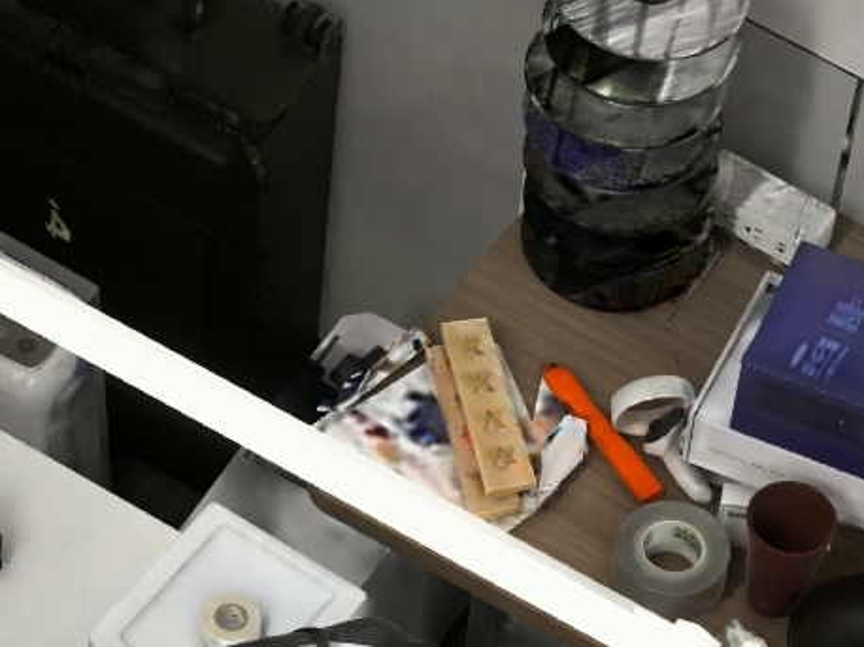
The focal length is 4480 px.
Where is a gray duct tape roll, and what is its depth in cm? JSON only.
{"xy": [644, 580], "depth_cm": 441.4}
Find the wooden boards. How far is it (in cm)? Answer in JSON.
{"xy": [510, 470], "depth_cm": 448.6}
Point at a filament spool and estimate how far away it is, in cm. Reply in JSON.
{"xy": [538, 170], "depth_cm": 462.0}
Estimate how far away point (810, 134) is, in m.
4.773
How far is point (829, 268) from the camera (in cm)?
442.8
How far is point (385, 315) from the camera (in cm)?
542.4
